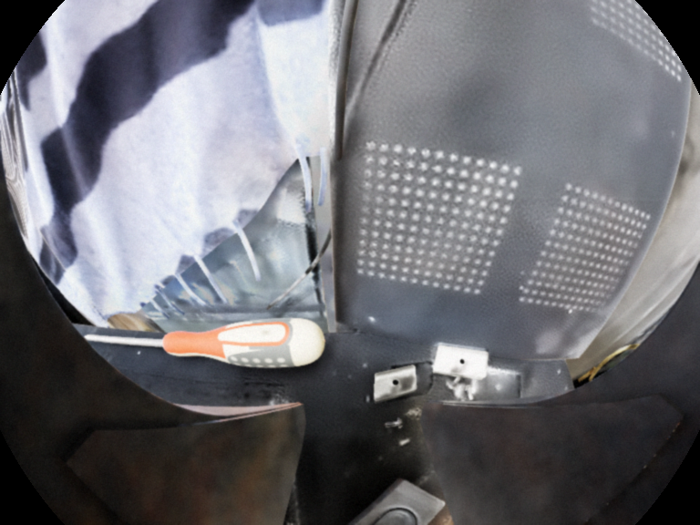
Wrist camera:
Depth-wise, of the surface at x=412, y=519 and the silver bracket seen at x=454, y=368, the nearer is the surface at x=412, y=519.
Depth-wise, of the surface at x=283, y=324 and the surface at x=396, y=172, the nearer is the surface at x=396, y=172.
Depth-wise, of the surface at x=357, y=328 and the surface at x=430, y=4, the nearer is the surface at x=430, y=4.
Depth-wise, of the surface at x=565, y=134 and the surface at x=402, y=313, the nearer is the surface at x=565, y=134.
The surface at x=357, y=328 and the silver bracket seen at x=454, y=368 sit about 2.8 inches from each other.
